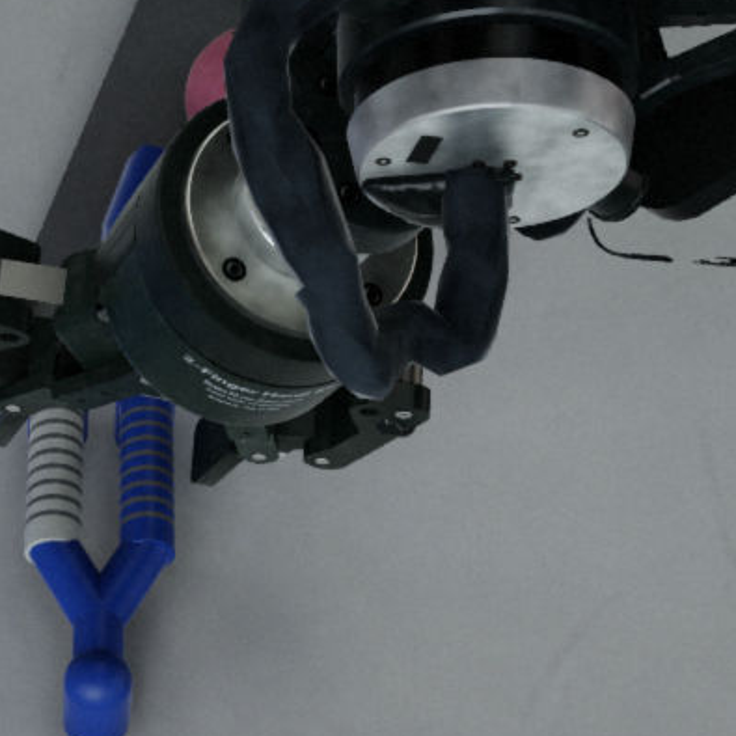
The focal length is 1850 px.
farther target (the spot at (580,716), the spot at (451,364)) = the spot at (580,716)
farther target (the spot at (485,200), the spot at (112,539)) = the spot at (112,539)
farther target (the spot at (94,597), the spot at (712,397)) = the spot at (712,397)
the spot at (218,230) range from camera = 438 mm
